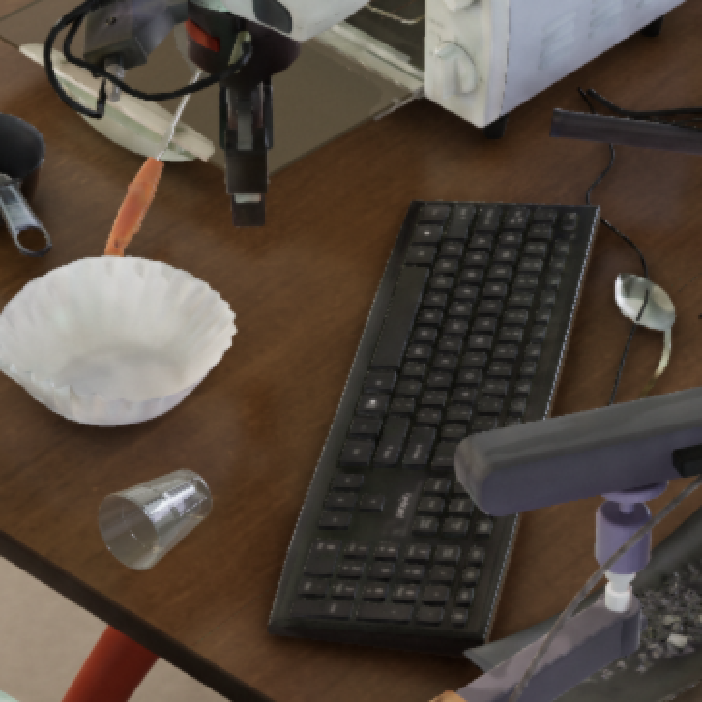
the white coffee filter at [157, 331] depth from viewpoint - 2.70 m
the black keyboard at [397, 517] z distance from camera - 2.55 m
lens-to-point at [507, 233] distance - 2.77 m
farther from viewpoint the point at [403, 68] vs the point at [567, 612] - The point at [403, 68]
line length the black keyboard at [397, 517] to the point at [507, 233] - 0.30 m
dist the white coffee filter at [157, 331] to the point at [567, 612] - 0.76 m
